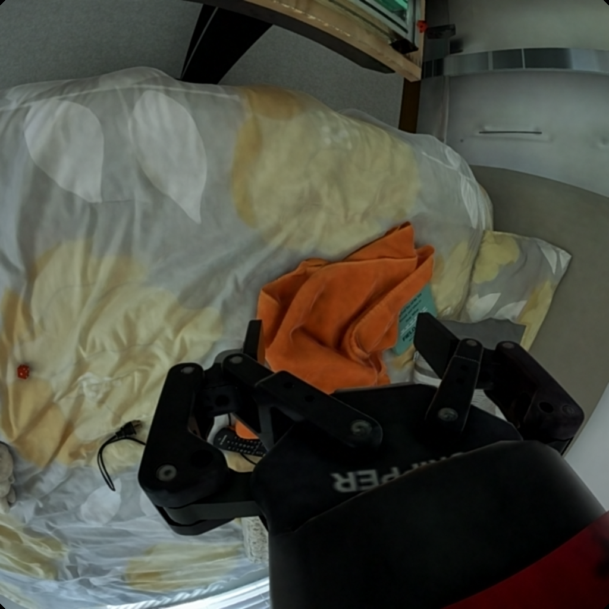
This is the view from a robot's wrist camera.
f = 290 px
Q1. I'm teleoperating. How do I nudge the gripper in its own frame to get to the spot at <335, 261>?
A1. It's 57 millimeters right, 43 millimeters down and 332 millimeters forward in the gripper's frame.

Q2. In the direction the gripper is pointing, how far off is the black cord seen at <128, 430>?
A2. About 167 millimeters, forward only.

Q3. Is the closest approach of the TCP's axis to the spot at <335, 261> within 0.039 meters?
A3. No.

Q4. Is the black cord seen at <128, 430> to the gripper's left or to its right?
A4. Left, I think.

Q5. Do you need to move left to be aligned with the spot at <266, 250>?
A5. Yes.

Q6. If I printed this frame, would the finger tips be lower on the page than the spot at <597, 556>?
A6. No.

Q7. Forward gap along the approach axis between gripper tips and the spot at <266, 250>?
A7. That'd be 287 millimeters.

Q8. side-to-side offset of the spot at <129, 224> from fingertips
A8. I'd say 231 millimeters left.

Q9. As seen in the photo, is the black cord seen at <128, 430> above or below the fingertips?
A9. In the photo, the black cord seen at <128, 430> is below the fingertips.

